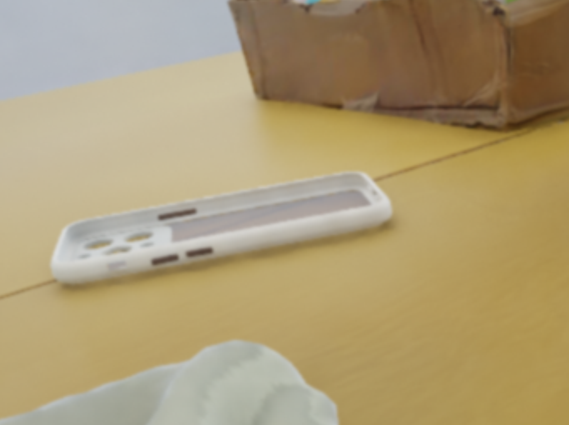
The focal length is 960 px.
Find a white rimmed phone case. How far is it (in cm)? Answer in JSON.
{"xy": [207, 234], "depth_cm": 45.3}
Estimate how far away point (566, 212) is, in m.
0.417
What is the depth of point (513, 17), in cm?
55.2
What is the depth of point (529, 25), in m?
0.550
